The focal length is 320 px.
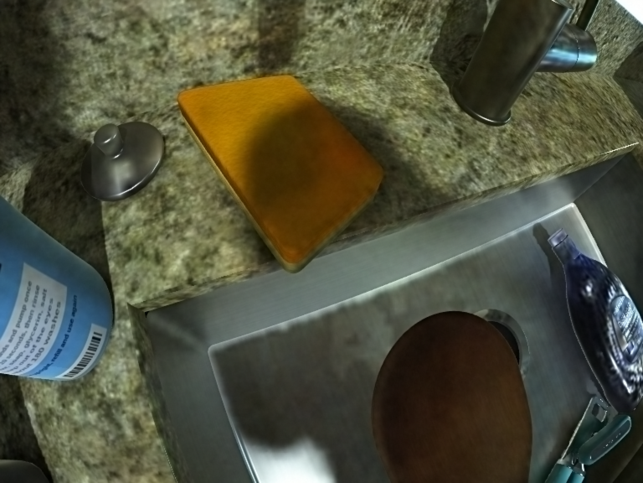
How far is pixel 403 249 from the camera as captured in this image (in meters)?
0.217

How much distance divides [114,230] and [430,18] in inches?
9.84

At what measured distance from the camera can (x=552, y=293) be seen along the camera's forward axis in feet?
1.057

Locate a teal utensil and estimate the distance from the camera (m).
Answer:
[594, 444], 0.203 m

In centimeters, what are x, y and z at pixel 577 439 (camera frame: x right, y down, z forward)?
(28.6, 22.2, 23.0)

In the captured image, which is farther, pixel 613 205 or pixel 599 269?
pixel 613 205

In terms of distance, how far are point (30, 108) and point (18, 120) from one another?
0.014m

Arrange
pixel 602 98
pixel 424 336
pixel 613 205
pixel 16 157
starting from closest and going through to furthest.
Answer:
pixel 424 336
pixel 16 157
pixel 602 98
pixel 613 205

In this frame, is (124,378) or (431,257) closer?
(124,378)

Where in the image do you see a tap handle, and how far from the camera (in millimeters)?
(585,63), 165 millimeters

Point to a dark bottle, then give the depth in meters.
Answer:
(596, 327), 0.260 meters

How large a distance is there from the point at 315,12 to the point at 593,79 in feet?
1.325

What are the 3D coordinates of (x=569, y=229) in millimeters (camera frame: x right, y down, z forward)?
(354, -17, 364)

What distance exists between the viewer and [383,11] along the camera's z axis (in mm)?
174

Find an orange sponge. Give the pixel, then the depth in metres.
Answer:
(317,185), 0.134 metres

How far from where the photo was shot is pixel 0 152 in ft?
0.451

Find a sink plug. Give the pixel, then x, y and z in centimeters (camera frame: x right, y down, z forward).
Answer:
[108,179], at (-11.6, -3.3, 14.6)

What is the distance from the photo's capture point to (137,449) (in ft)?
0.344

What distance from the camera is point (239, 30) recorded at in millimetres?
157

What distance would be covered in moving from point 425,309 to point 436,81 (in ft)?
0.688

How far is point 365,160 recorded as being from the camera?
14.2cm

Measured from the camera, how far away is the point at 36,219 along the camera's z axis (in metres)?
0.143

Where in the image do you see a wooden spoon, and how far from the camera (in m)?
(454, 390), 0.110 m
